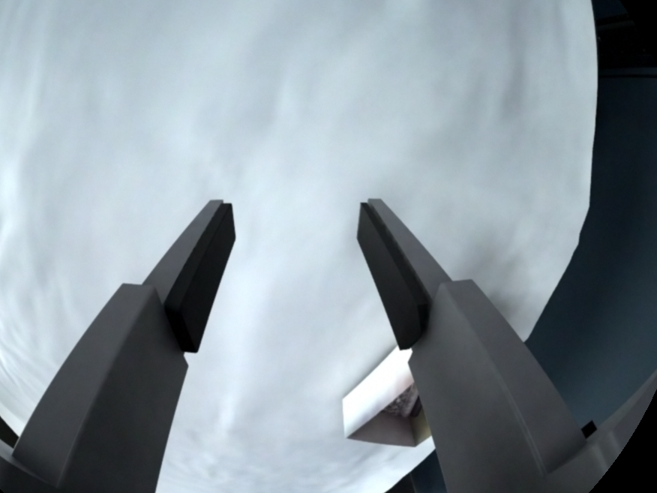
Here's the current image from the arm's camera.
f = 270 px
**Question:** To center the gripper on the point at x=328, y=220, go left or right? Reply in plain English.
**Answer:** Right, that's it.

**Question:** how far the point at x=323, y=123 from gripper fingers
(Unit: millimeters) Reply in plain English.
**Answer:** 94 mm away.

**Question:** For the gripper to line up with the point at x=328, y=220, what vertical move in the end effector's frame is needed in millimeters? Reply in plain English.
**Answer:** I'd say 38 mm down.

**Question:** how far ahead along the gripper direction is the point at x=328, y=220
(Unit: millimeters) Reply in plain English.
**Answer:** Around 78 mm to go.

